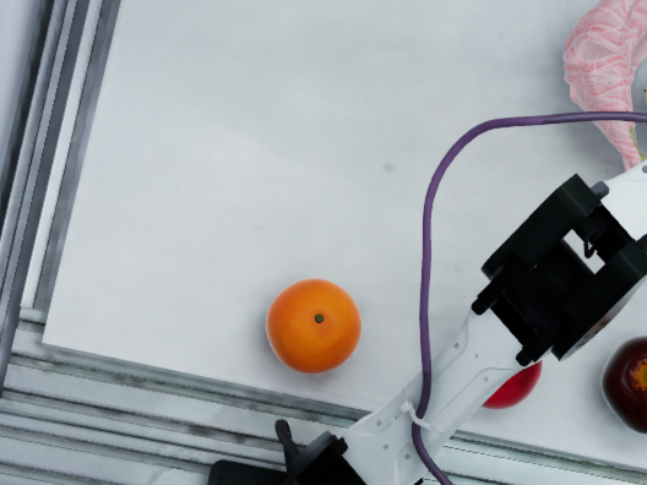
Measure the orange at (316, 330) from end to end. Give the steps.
Physical size ≈ 7.7 cm
Endpoints: (292, 283), (335, 368)
Apparent size = √((335 - 292)² + (368 - 283)²) = 95 px
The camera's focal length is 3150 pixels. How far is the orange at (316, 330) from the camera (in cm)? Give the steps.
Distance from the camera = focal length × physical size / apparent size = 3150 × 7.7 / 95 = 255.3 cm
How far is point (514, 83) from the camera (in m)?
2.701
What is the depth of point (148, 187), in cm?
264.6
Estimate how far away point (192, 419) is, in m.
2.615
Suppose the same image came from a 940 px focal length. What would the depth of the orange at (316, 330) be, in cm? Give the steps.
Distance from the camera = focal length × physical size / apparent size = 940 × 7.7 / 95 = 76.2 cm
